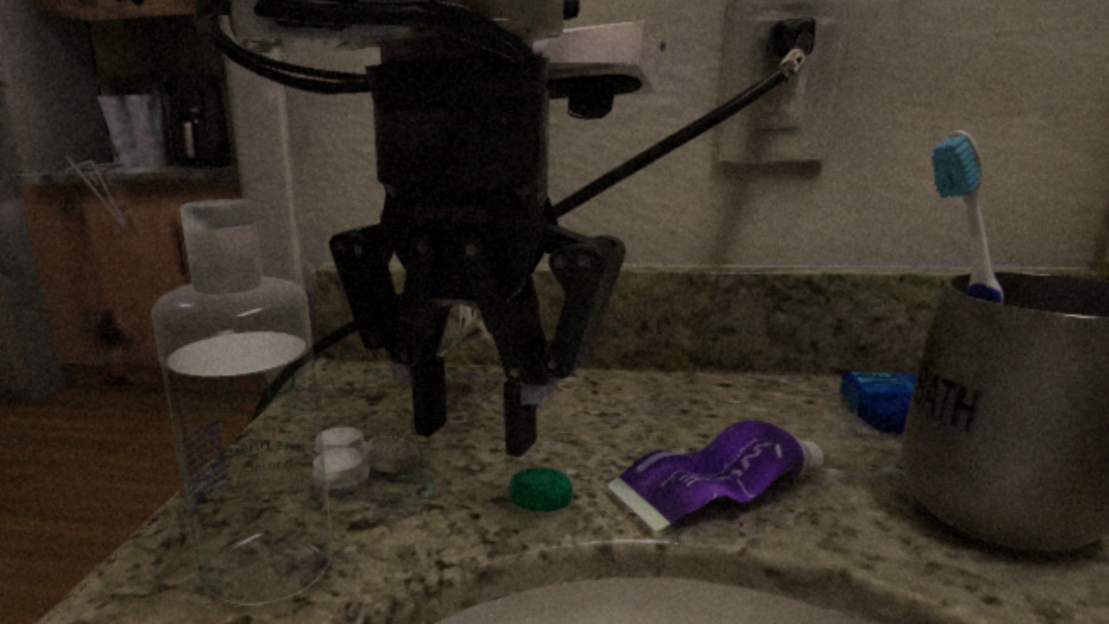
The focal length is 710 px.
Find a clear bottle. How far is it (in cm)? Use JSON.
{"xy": [254, 403], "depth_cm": 25.9}
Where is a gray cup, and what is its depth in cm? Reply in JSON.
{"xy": [1081, 388], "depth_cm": 27.0}
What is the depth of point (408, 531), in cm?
34.0
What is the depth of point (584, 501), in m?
0.361
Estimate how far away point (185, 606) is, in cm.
29.4
